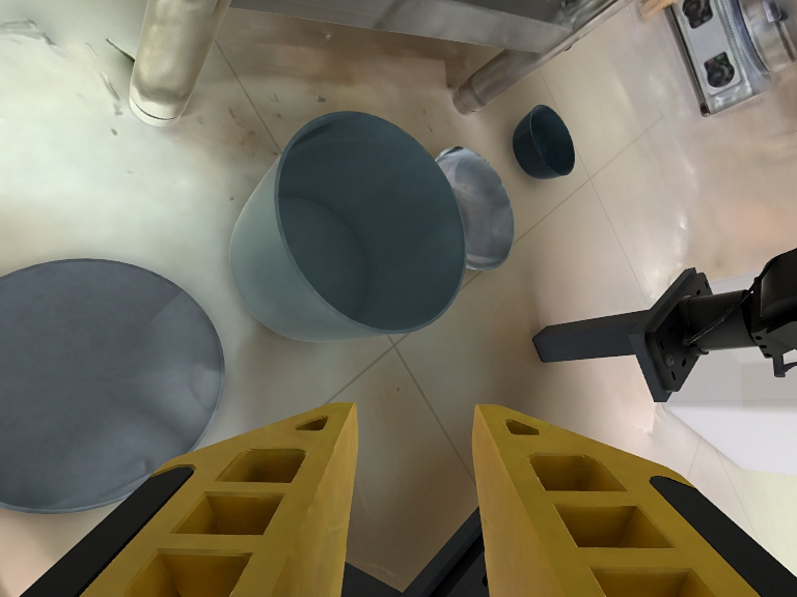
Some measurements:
How far forward is the big teal-grey pot at x=313, y=265, measured from the fingertips along where the gripper points?
[A] 339 mm [B] 227 mm
-> A
Determine the axial distance between the fingertips and the spot at pixel x=133, y=91.
[A] 319 mm [B] 578 mm
-> A
How far does the spot at pixel x=82, y=289 sit to either side of the jaws?
[A] 246 mm right [B] 246 mm left
-> B
How far does the big teal-grey pot at x=313, y=265 sit to either side of the jaws?
[A] 100 mm left [B] 100 mm right
-> A
Which way should the end effector shift to line up with the spot at pixel x=133, y=91, left or right?
[A] right [B] left
-> B
Gripper-to-spot at pixel x=175, y=448 alignment offset, please.
[A] 180 mm right; 206 mm up [B] 180 mm right; 206 mm down [C] 180 mm left; 206 mm up [D] 180 mm left; 206 mm down
-> D
gripper pushed 280 mm where it points... still short of the spot at pixel x=175, y=448?
[A] Yes [B] No
-> B
How much more must the gripper move forward for its fingers to be level with the spot at pixel x=82, y=289?
[A] 25 mm [B] 213 mm [C] 51 mm [D] 104 mm
-> B
